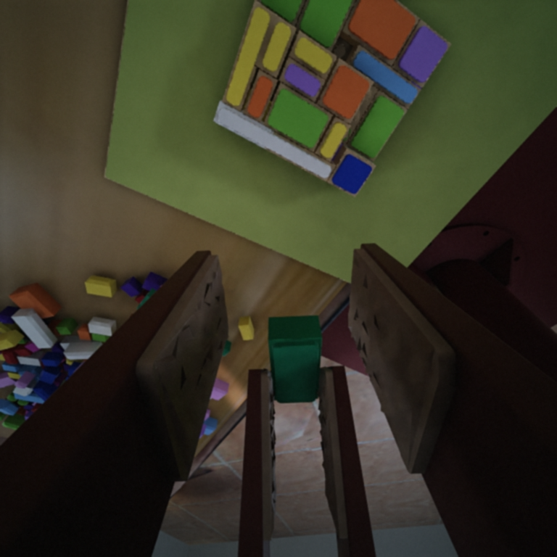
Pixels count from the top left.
> Tell me the width of the white brick at pixel <31, 326> in the real world. Report lengths in millimeters.
I'd say 14 millimeters.
> Of the white brick at pixel <31, 326> and the green brick at pixel <299, 379>, which is a longer way from the camera?
It's the white brick.
> How far off is the orange brick at pixel <25, 301> from whoever took this picture? Report lengths in millimeters.
191 millimeters from the camera.
> Okay, and how long is the white brick at pixel <31, 326>? Report lengths in millimeters.
It measures roughly 34 millimeters.
